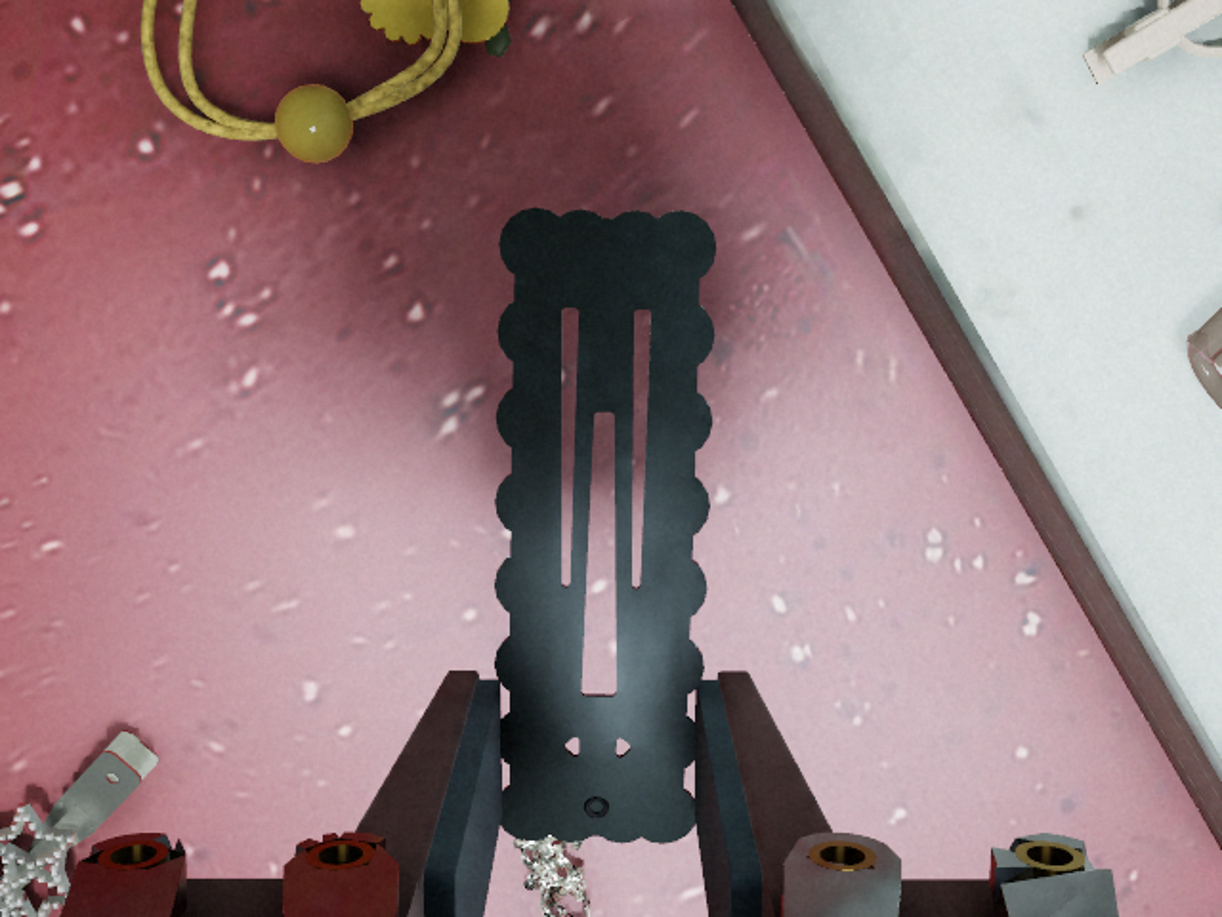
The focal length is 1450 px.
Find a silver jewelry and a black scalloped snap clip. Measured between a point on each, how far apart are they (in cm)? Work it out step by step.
Silver jewelry: pixel (548, 847), depth ≈ 28.4 cm
Black scalloped snap clip: pixel (682, 339), depth ≈ 18.5 cm
Gap across the image ≈ 9.4 cm
Depth gap = 28.4 − 18.5 = 9.9 cm
Distance = √(gap across the image² + depth gap²) = √(9.4² + 9.9²) = 13.7 cm
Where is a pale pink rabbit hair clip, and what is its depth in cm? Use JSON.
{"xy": [1190, 14], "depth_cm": 24.9}
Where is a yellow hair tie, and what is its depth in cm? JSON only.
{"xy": [308, 119], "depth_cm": 24.9}
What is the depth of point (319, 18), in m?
0.259
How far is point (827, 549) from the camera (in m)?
0.276
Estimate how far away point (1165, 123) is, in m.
0.260
